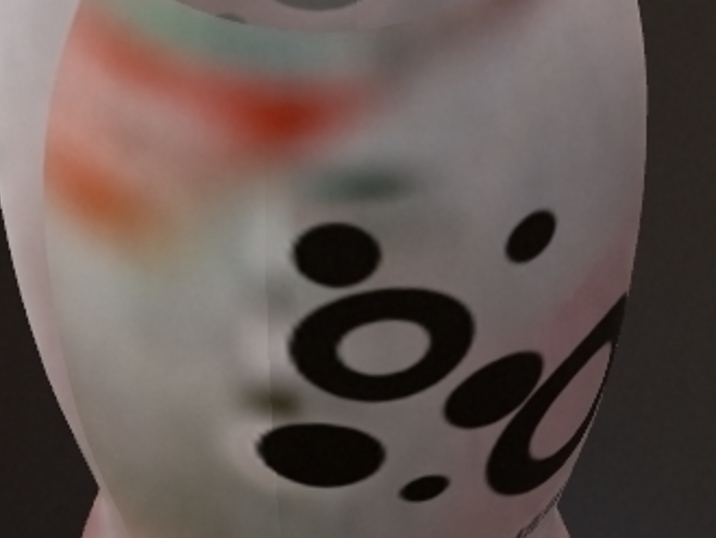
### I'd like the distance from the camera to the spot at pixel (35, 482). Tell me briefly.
49.3 centimetres.

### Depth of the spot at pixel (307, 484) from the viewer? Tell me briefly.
Looks like 34.5 centimetres.

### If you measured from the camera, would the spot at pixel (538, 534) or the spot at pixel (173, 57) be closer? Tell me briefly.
The spot at pixel (173, 57) is nearer the lens.

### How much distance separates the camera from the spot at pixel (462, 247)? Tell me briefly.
Its depth is about 31.8 centimetres.

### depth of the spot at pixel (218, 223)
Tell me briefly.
Its depth is about 31.6 centimetres.

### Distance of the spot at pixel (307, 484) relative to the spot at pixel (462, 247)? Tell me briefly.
Just about 3.9 centimetres.

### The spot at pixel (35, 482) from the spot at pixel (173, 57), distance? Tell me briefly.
Around 19.3 centimetres, point to point.

